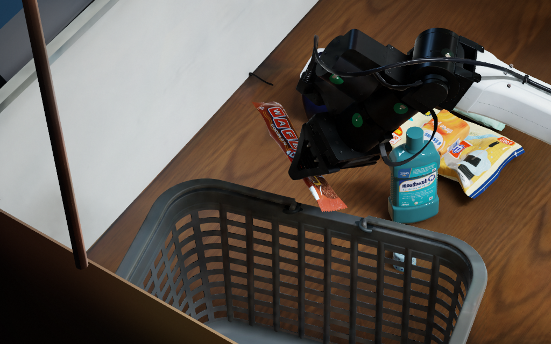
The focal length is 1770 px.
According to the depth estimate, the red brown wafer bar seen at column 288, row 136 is 7.2 feet from the camera.
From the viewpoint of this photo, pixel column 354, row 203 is 8.7 feet away.
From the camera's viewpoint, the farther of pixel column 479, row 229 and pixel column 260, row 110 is pixel column 479, row 229.
